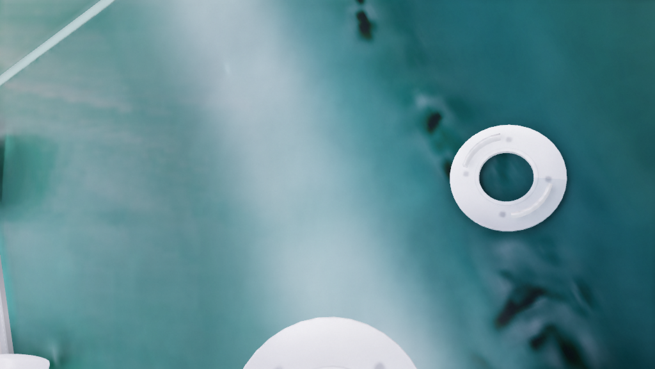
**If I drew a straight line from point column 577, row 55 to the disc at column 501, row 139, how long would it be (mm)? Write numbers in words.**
Forty-eight millimetres.

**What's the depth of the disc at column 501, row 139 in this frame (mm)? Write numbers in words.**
Two hundred millimetres.

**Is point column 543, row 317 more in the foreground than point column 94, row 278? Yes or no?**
Yes.

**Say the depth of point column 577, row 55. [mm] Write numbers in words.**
One hundred ninety-nine millimetres.

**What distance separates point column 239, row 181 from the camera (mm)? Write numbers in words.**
Two hundred forty-six millimetres.

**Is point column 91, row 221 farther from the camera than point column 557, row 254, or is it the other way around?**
Point column 91, row 221.

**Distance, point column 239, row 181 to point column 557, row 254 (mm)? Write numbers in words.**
One hundred fifty-four millimetres.

